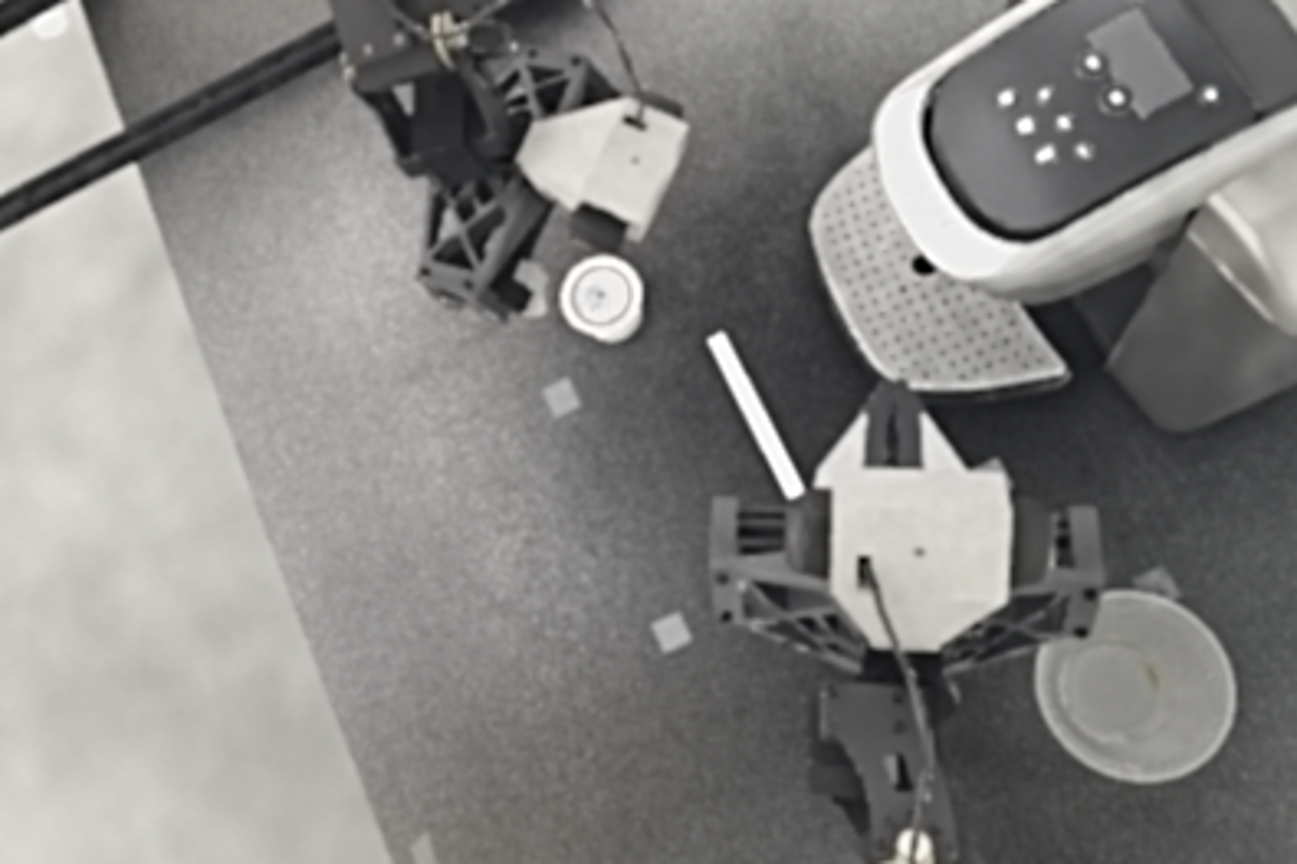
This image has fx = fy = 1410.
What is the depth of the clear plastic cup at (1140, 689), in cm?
74.3
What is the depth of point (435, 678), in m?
0.923
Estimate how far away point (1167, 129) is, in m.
0.571
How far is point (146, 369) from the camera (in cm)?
188.7
